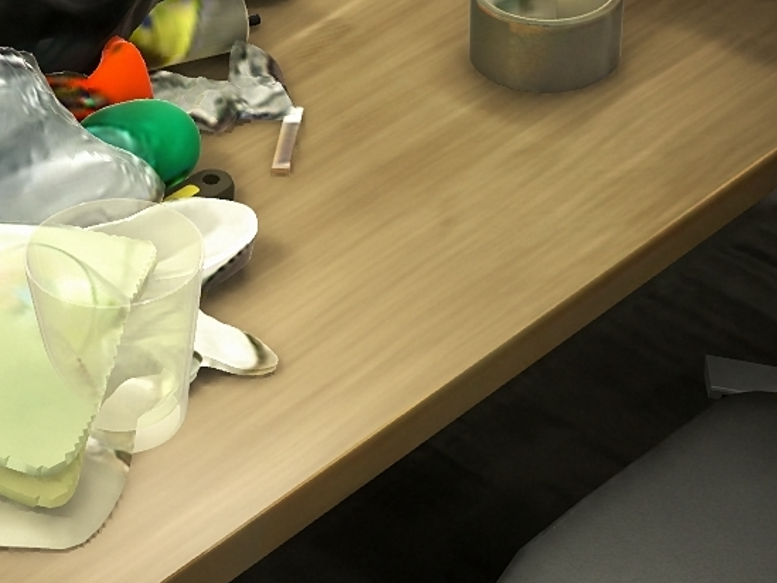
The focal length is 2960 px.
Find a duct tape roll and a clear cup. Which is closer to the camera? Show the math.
Duct tape roll: at (517, 41), depth ≈ 171.1 cm
Clear cup: at (153, 361), depth ≈ 143.9 cm
Comparison: 143.9 < 171.1
Answer: clear cup
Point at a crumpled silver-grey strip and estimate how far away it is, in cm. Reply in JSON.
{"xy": [241, 91], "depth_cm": 171.8}
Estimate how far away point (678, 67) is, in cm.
174.7
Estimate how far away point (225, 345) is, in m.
1.532
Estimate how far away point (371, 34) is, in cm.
178.5
